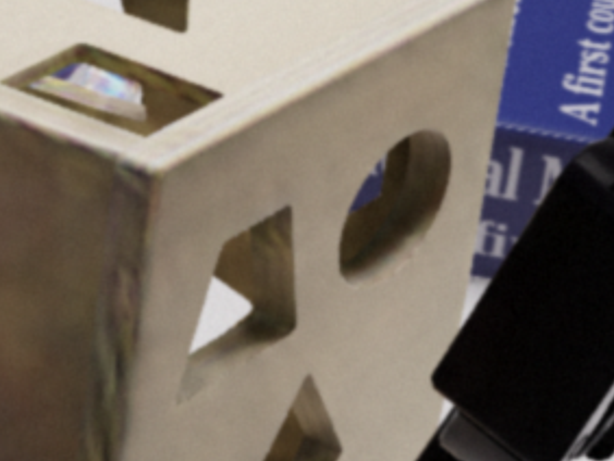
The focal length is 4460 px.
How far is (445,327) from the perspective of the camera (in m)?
0.942

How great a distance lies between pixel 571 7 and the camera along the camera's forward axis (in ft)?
3.821

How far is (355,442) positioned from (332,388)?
2.5cm

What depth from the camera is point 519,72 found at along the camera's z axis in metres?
1.127

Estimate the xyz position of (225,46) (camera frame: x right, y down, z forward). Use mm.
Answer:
(-16, -37, 890)

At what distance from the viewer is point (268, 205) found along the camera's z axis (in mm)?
848

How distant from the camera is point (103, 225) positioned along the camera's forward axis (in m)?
0.815

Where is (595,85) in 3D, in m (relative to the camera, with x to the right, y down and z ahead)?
(0.073, -0.036, 1.126)

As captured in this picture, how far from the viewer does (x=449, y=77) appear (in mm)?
901

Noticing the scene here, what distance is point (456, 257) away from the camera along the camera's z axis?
0.934 meters

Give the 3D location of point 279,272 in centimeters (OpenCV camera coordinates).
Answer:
(-0.5, 0.8, 87.0)

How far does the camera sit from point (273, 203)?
2.787 ft

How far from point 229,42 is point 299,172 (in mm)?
48

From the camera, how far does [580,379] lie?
2.460ft
